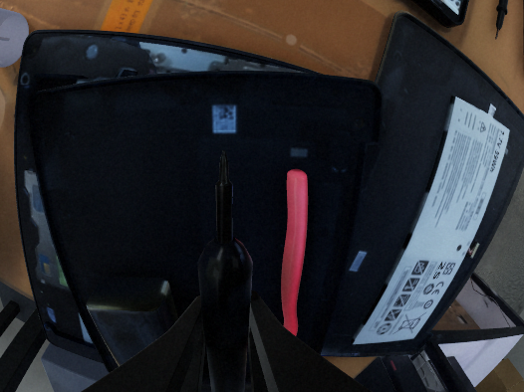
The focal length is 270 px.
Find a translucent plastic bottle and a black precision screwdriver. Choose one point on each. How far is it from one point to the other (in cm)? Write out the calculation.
Translucent plastic bottle: pixel (5, 30), depth ≈ 10.2 cm
Black precision screwdriver: pixel (224, 333), depth ≈ 9.1 cm
Offset across the image ≈ 20.1 cm
Depth offset = 10.2 − 9.1 = 1.1 cm
Distance = √(offset across the image² + depth offset²) = √(20.1² + 1.1²) = 20.1 cm
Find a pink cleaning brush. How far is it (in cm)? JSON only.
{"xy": [294, 233], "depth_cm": 14.2}
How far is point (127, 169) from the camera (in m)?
0.144
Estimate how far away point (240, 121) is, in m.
0.136
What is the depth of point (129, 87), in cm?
12.7
